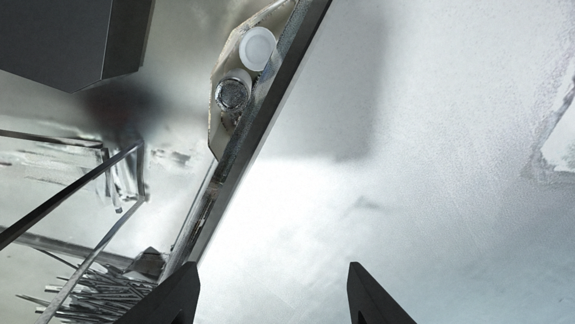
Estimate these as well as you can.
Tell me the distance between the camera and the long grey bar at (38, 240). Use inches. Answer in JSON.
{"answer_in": 40.8}
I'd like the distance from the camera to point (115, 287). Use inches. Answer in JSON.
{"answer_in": 46.1}
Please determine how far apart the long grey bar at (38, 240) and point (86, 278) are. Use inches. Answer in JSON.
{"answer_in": 10.1}
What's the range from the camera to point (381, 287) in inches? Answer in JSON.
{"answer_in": 2.9}
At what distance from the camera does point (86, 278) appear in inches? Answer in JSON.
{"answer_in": 44.9}
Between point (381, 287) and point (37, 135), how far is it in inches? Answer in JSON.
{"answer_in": 43.0}
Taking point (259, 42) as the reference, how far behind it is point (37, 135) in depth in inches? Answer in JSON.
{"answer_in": 8.2}
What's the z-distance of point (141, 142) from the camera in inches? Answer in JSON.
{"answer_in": 36.1}
